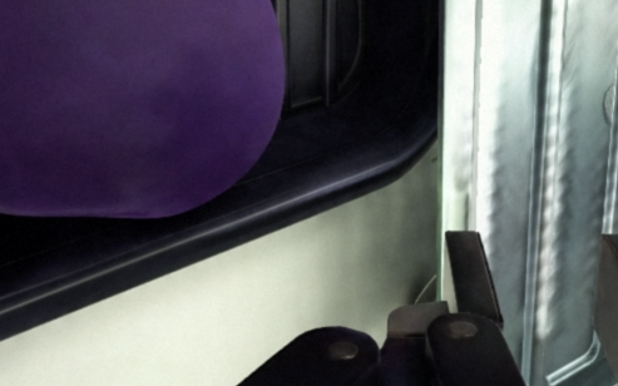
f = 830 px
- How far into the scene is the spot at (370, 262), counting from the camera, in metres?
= 0.287
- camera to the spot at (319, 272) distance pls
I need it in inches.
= 10.7
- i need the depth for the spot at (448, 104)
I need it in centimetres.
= 20.2
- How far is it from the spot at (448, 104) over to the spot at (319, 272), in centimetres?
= 9.0
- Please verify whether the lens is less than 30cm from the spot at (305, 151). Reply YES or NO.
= YES.
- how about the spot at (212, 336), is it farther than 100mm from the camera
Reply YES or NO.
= YES.
